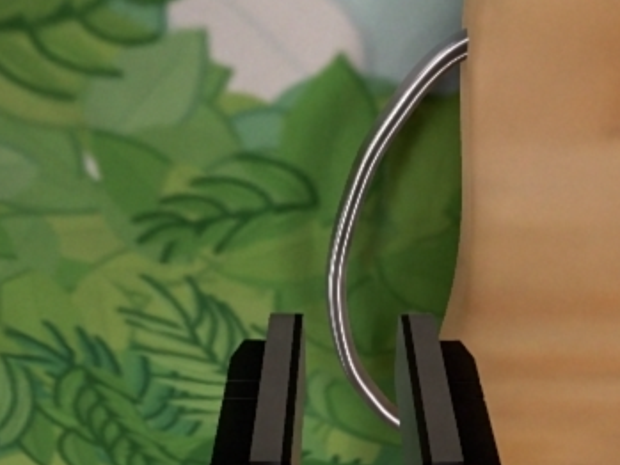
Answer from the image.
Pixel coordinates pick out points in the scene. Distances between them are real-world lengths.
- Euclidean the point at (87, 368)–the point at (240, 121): 9.0 cm.
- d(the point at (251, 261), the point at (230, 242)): 0.8 cm.
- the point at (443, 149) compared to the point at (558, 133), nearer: The point at (558, 133).
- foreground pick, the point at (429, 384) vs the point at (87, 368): The point at (429, 384).
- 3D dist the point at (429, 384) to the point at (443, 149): 5.5 cm.
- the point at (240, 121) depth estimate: 15.6 cm.
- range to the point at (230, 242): 17.5 cm.
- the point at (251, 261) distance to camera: 17.9 cm.
